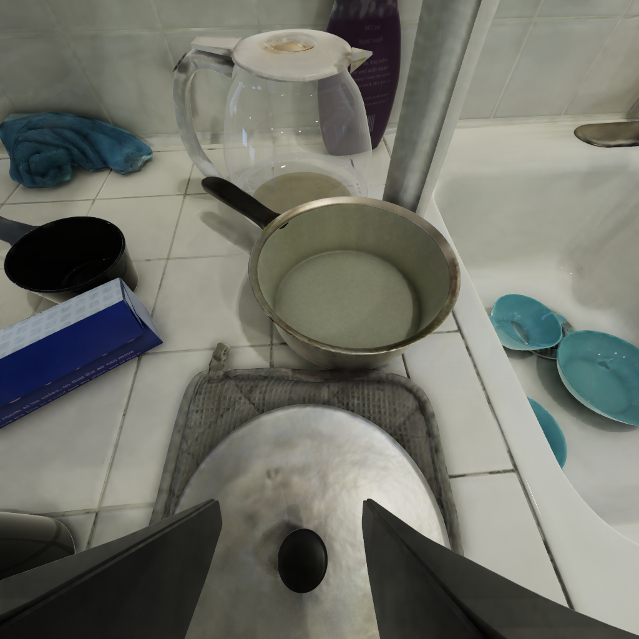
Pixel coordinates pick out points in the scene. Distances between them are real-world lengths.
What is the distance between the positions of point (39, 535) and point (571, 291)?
0.735 m

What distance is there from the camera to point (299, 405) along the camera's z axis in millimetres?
196

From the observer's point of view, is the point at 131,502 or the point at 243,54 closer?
the point at 131,502

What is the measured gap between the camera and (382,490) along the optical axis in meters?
0.167

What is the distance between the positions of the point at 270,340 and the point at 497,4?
0.265m

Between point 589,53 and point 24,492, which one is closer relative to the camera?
point 24,492

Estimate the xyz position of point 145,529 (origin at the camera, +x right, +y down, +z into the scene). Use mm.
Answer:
(-37, 44, 61)

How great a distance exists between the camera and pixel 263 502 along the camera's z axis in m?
0.163

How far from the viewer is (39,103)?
1.283 feet

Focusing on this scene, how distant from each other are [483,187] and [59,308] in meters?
0.509

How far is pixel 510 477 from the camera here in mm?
198

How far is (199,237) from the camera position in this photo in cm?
32.9

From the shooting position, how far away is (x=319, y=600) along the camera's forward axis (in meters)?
0.142

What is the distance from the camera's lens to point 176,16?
334 millimetres

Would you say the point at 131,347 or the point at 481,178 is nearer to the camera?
the point at 131,347

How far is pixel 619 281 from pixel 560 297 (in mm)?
80

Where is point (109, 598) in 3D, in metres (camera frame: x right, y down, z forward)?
(-0.033, 0.044, 0.046)
